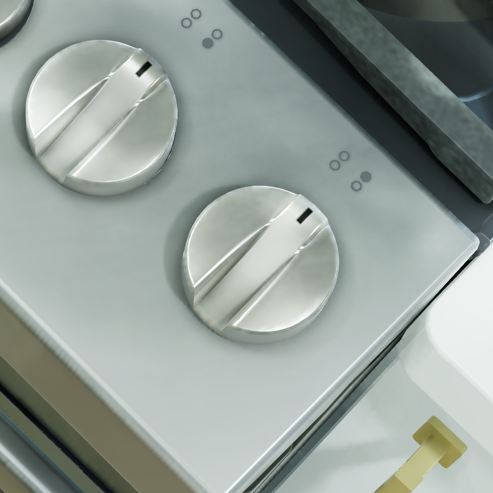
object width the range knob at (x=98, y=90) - 5 centimeters.
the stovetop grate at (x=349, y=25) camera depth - 74 centimeters.
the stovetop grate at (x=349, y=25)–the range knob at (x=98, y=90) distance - 9 centimeters.
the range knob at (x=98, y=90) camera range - 73 centimeters.
